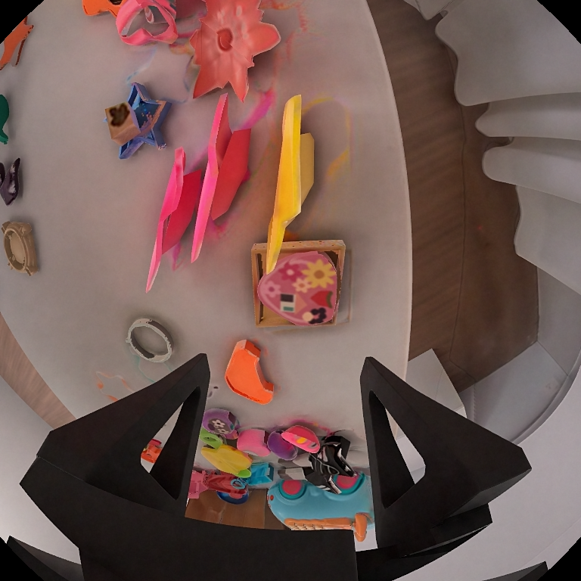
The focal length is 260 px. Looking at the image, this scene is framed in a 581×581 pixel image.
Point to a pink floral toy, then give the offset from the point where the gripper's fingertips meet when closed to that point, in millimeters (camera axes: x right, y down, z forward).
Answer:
(309, 300), offset (14, -27, 48)

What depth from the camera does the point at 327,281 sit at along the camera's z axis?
15.1 centimetres

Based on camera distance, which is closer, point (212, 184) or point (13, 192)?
point (212, 184)

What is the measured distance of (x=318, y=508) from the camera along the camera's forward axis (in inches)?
10.31

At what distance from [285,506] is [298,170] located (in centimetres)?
38.4

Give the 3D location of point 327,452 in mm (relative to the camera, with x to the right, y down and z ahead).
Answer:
(38, 169, 236)

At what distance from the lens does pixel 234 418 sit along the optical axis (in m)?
0.242

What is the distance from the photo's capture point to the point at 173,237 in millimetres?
145

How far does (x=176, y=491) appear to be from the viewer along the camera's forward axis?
0.071 metres

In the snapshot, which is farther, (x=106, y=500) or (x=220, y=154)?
(x=220, y=154)

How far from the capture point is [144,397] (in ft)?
0.212

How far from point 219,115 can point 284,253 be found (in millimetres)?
87

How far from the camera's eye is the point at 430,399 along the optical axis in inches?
2.59

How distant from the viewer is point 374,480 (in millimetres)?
79

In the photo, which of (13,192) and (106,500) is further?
(13,192)

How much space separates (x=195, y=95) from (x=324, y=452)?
0.319m

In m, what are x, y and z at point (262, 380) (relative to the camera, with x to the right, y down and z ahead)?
(-0.023, 0.075, 0.208)
